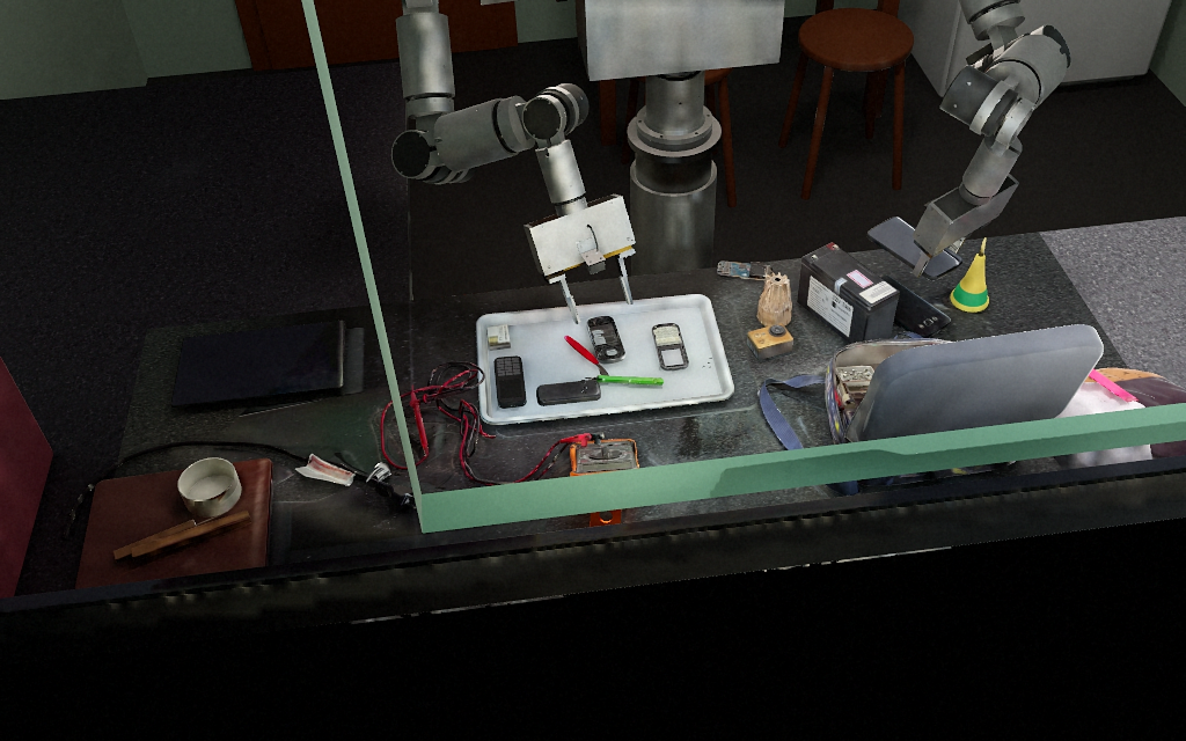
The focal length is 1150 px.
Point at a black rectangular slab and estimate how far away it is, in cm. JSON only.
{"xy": [200, 365], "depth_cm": 180.5}
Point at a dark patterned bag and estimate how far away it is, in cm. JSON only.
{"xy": [1009, 379], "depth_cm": 143.8}
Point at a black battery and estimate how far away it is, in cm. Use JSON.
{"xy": [861, 316], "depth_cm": 175.7}
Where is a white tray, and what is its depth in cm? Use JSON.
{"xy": [558, 364], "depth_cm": 180.1}
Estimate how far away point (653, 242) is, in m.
2.13
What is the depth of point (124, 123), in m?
2.35
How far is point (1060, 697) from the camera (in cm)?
192.0
